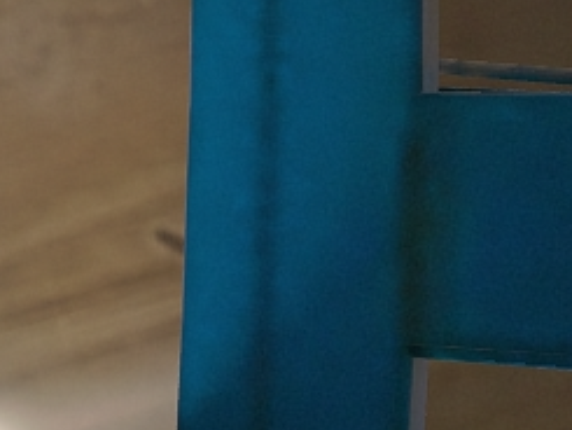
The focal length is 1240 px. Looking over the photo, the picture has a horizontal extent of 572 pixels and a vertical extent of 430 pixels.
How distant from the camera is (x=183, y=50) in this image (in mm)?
160

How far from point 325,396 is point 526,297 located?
17mm

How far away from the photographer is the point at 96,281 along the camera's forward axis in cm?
16.0

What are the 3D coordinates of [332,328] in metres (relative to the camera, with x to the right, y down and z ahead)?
(0.004, 0.009, 0.097)

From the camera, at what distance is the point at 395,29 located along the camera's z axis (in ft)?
0.31

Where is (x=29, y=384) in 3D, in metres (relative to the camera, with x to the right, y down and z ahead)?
(-0.033, 0.022, 0.159)

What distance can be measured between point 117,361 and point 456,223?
3.04 inches

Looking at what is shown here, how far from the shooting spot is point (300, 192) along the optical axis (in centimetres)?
9.8

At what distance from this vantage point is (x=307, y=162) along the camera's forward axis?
0.320 feet

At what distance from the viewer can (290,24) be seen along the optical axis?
0.321 feet

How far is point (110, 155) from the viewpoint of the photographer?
0.523 feet

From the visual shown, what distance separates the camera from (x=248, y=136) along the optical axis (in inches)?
3.90

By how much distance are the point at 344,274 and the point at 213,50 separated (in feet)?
0.07

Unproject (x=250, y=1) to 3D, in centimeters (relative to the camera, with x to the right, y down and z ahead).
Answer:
(-0.3, -1.7, 9.9)

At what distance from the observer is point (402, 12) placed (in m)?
0.10
